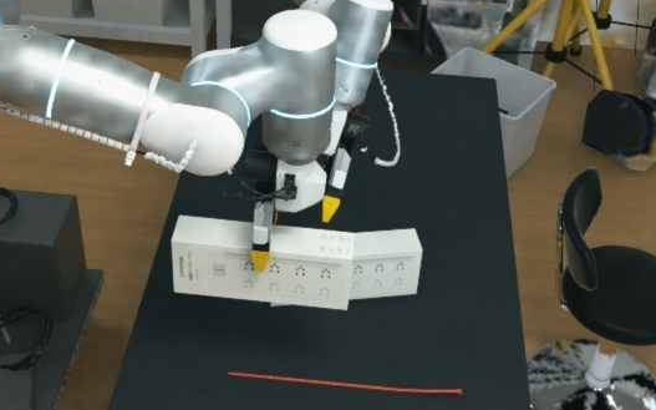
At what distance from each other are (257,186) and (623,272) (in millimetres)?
1325

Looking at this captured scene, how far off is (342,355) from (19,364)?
992 millimetres

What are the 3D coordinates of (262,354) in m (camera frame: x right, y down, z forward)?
(-0.116, 0.263, 1.748)

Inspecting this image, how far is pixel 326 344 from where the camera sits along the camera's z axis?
1.774m

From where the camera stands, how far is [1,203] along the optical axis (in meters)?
2.491

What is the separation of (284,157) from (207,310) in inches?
21.32

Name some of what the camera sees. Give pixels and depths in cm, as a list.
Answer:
- long white box (213, 272): 155.0 cm
- stool (625, 281): 242.8 cm

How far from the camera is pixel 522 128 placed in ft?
10.658

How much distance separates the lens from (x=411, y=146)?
2.251 meters

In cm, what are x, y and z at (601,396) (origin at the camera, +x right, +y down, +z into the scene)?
(72.1, 50.4, 261.1)

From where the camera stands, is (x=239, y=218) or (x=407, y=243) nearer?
(x=407, y=243)

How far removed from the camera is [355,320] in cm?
182.3

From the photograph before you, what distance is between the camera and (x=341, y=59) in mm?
1683

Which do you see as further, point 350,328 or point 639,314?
point 639,314

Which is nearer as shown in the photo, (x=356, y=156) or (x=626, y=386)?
(x=356, y=156)

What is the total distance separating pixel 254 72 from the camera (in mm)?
1280

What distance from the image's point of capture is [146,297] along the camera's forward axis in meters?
1.842

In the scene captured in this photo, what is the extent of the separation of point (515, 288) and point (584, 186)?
1.906 feet
